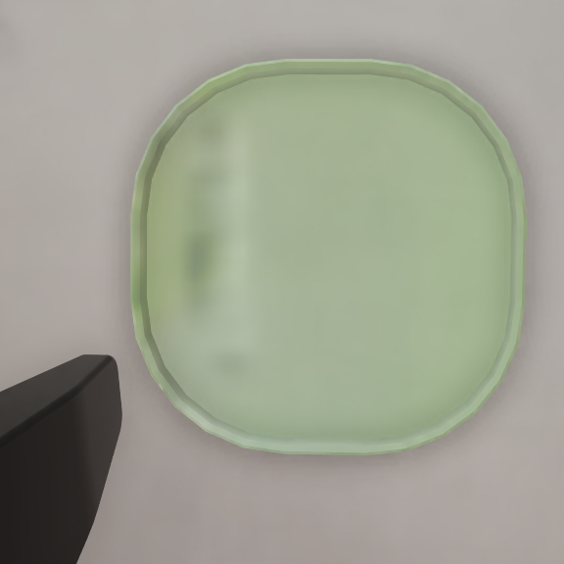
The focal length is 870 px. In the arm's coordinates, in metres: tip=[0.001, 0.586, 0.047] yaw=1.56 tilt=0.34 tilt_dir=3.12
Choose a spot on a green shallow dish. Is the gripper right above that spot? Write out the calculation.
Green shallow dish: at (344, 283)
Spot straight below the gripper: (424, 363)
Error right in the picture ≈ -0.014 m
Error up in the picture ≈ 0.013 m
Picture right, in the arm's axes = (cos(yaw), sin(yaw)) = (cos(1.56), sin(1.56)) = (0.011, 1.000)
Picture up, in the arm's axes = (-sin(yaw), cos(yaw)) = (-1.000, 0.011)
Move = error right × picture right + error up × picture up = -0.014 × (0.011, 1.000) + 0.013 × (-1.000, 0.011) = (-0.013, -0.014) m
New position = tip + move = (0.001, 0.586) + (-0.013, -0.014) = (-0.012, 0.572) m
Length of the move = √((-0.013)² + (-0.014)²) = 0.019 m
Lined up (within 0.02 m)? 0.019 < 0.02, so yes
